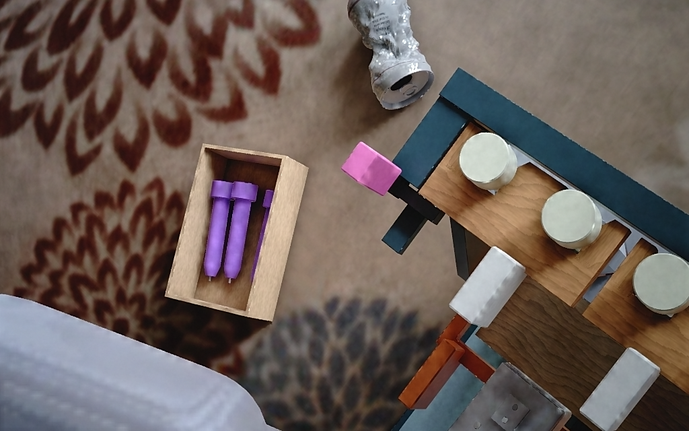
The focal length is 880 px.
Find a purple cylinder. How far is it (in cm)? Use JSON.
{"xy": [221, 196], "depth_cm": 84.3}
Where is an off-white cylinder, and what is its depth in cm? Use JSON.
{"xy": [566, 218], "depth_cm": 38.1}
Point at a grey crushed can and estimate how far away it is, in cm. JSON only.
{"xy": [398, 62], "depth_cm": 76.6}
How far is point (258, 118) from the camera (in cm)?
87.5
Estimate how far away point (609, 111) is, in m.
0.730
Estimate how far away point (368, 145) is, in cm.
81.8
